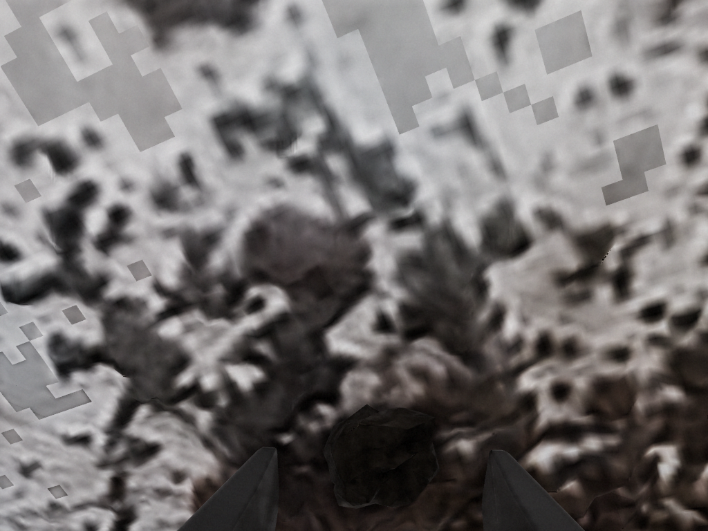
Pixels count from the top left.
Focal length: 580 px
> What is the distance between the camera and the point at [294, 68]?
0.086 m.
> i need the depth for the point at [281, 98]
0.087 m.
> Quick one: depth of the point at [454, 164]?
0.091 m.
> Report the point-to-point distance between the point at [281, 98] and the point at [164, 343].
0.051 m.
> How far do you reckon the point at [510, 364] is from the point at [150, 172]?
0.070 m.
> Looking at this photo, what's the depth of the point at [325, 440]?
0.112 m.
